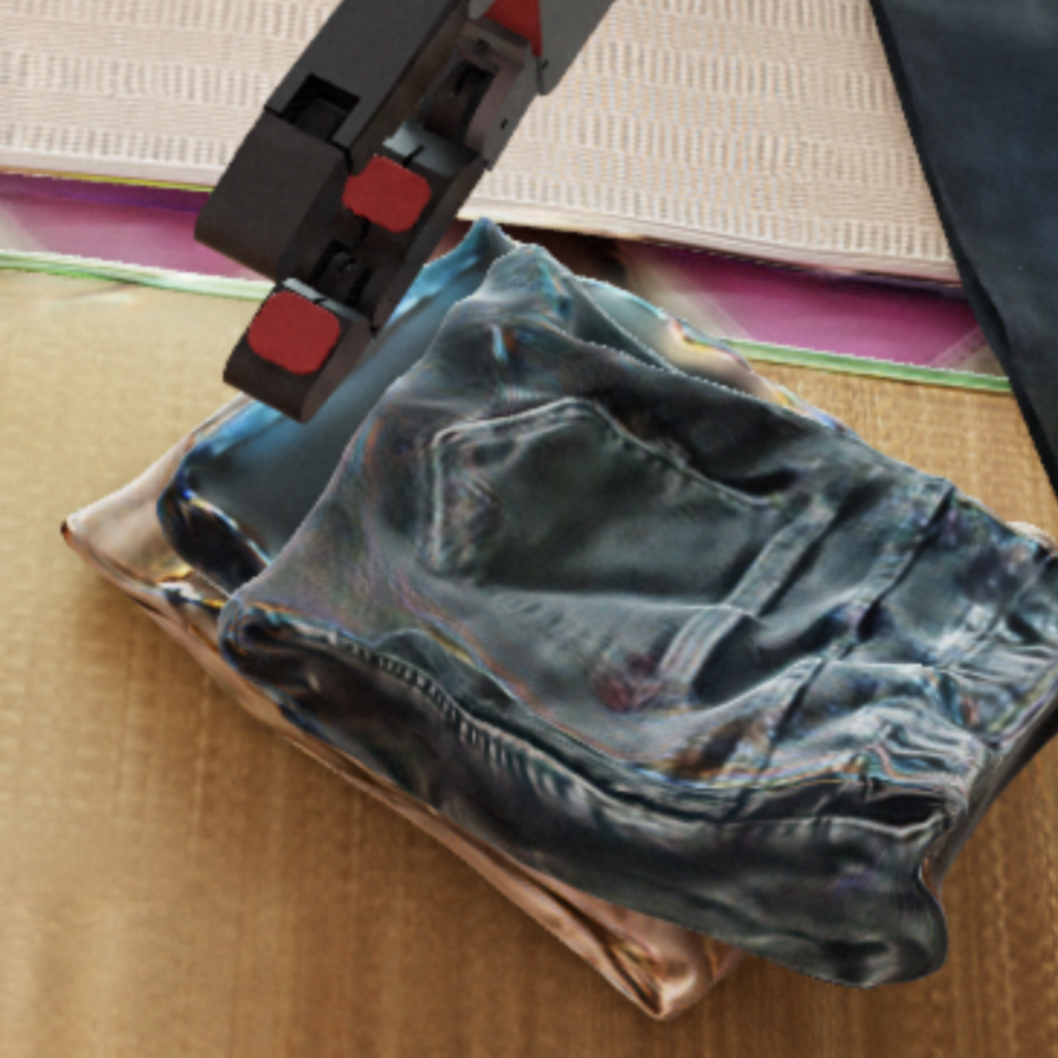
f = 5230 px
**Question:** To pick up the folded jeans at [679, 702], how wide is it across?
A. 0.2m
B. 0.3m
**Answer:** B

**Question:** What depth would a depth sensor at the camera report for the folded jeans at [679, 702]?
A. 3.3m
B. 2.1m
C. 0.8m
D. 1.3m
**Answer:** B

